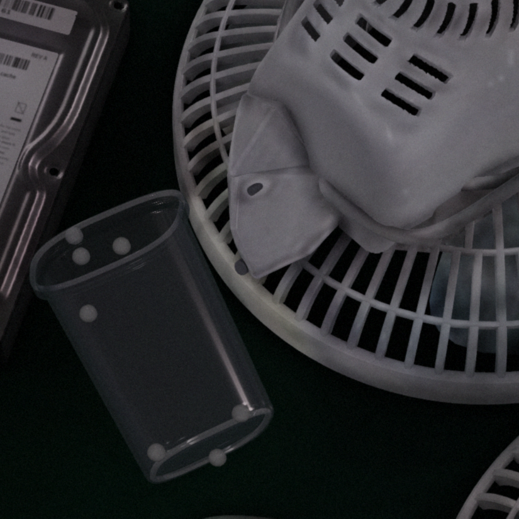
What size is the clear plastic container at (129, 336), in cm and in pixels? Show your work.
True span ≈ 9.1 cm
Opposite edges: (97, 214), (202, 466)
Apparent span = √((202 - 97)² + (466 - 214)²) = 273 px
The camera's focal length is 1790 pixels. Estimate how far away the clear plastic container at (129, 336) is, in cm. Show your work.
Depth = focal length × true span / apparent span = 1790 × 9.1 / 273 = 59.7 cm
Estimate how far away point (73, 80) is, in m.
0.639
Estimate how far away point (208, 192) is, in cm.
63.0
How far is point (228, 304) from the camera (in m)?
0.632
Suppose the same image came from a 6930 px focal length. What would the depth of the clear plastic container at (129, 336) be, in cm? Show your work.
Depth = focal length × true span / apparent span = 6930 × 9.1 / 273 = 231.0 cm
